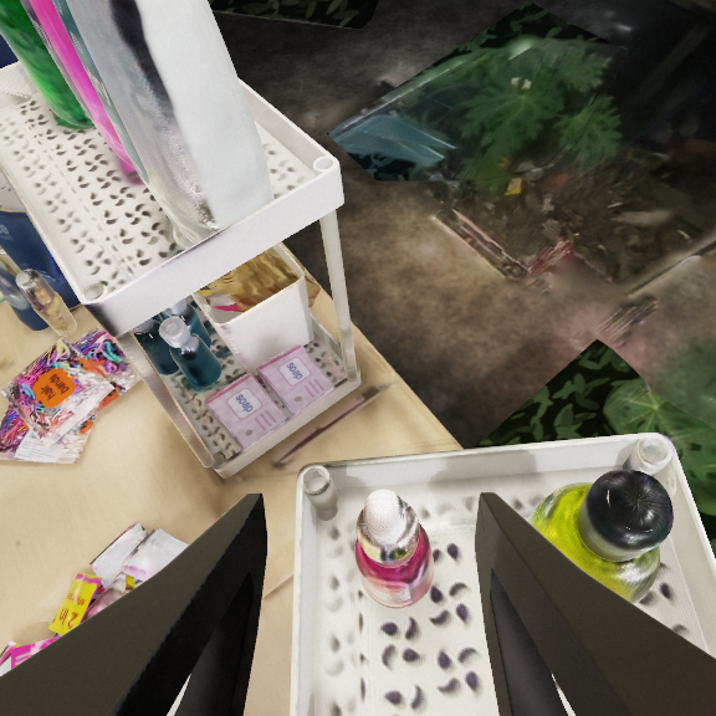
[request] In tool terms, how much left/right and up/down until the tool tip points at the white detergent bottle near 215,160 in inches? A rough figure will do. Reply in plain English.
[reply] The lateral and vertical move bringing the gripper in line with the white detergent bottle near 215,160 is 3 inches left and 1 inch up.
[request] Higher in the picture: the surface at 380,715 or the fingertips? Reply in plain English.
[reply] In the picture, the fingertips appear higher than the surface at 380,715.
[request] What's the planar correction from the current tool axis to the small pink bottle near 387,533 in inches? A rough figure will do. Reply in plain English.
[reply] The planar move that aligns the end effector with the small pink bottle near 387,533 is 0 inches right and 2 inches down.
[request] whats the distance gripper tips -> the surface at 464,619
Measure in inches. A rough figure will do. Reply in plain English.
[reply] The distance from the fingertips to the surface at 464,619 is 6 inches.
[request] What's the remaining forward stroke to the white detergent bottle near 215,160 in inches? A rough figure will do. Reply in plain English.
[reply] The along-axis distance from the fingertips to the white detergent bottle near 215,160 works out to 9 inches.
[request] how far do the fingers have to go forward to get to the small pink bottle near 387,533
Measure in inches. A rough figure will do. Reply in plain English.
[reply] The forward distance from the fingertips along the gripper's pointing direction to the small pink bottle near 387,533 is 2 inches.
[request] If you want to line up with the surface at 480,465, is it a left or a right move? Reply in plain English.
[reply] From the hand's current position, the surface at 480,465 is to the right.
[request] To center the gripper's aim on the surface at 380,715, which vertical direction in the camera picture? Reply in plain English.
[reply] In this camera frame, the fingers aim at the surface at 380,715 once they move down.
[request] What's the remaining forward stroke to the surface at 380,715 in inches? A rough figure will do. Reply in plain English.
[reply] The approach-axis offset between the TCP and the surface at 380,715 is 2 inches.
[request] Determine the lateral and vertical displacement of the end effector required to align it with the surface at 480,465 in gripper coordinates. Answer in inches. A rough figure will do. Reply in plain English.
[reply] The alignment correction needed for the surface at 480,465 in the gripper's own frame is 2 inches right and 4 inches down.
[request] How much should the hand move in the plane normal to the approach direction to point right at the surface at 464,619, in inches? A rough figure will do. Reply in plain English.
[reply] To line the gripper up with the surface at 464,619 in its own frame, it should move 2 inches right and 5 inches down.
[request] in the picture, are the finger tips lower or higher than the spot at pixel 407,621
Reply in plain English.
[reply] The finger tips are higher in the picture.
